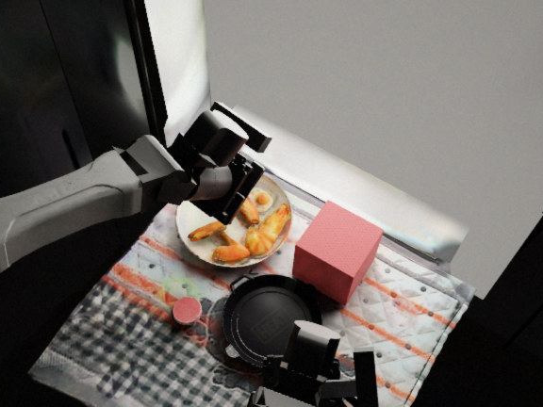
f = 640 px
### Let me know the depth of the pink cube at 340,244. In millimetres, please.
953

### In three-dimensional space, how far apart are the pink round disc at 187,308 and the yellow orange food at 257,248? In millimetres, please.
149

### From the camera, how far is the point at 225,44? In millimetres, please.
1146

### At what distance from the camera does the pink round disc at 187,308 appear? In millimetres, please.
970

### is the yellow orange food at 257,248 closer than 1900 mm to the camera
yep

